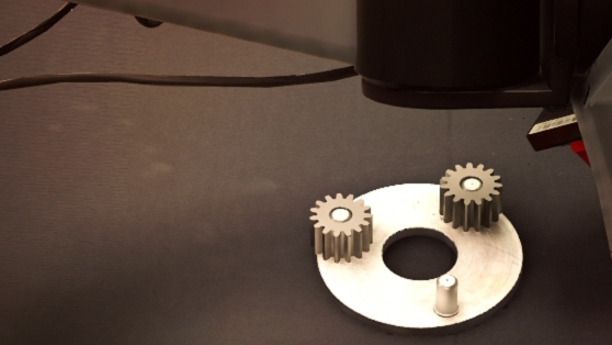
Weighing pixel column 236, row 10 against the silver gear at column 338, row 247 for camera distance, the nearer is pixel column 236, row 10.
Seen from the camera, pixel column 602, row 224 lies at a depth of 176 cm.
The depth gap between pixel column 489, row 97 and the farther pixel column 41, row 192 is 58 cm.
Measured from the camera, pixel column 47, row 196 is 179 cm away.
The estimated depth of the silver round plate at column 460, row 300 from the camera is 169 cm.
